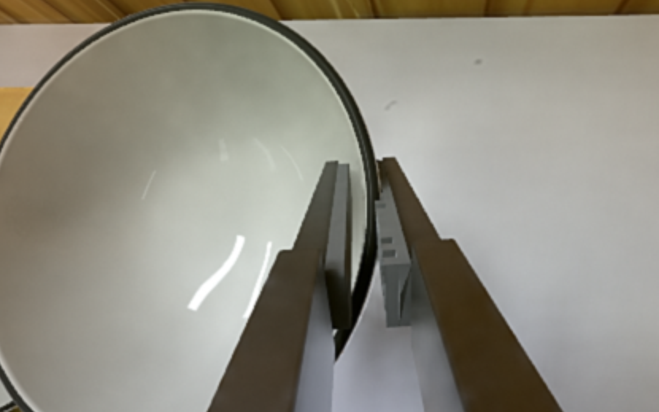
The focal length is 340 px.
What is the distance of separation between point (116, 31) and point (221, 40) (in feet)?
0.090

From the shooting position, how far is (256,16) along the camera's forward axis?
8.9 centimetres

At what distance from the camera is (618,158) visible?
0.285 metres

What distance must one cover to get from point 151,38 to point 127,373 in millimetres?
99

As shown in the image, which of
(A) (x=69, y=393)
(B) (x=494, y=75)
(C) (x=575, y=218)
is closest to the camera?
(A) (x=69, y=393)

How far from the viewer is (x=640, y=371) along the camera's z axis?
0.237 meters

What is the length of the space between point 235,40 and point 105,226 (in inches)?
3.16

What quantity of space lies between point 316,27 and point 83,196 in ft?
1.218

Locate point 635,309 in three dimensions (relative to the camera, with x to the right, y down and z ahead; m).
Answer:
(0.255, 0.086, 0.250)

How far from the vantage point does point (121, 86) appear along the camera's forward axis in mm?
117

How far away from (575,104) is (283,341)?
1.250 feet

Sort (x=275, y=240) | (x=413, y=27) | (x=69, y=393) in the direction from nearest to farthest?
(x=69, y=393), (x=275, y=240), (x=413, y=27)

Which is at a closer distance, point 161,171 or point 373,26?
point 161,171

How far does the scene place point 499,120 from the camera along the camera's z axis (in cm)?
32.9

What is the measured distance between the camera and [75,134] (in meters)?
0.118

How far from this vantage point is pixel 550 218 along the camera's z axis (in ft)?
0.950

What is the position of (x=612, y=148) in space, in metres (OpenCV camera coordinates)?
(0.255, -0.050, 0.289)

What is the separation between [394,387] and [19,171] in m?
0.297

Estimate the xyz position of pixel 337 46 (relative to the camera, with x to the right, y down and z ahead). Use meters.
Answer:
(0.013, -0.177, 0.411)

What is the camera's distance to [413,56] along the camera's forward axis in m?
0.377

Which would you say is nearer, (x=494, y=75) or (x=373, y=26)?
(x=494, y=75)

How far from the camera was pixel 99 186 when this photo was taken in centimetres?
12.7
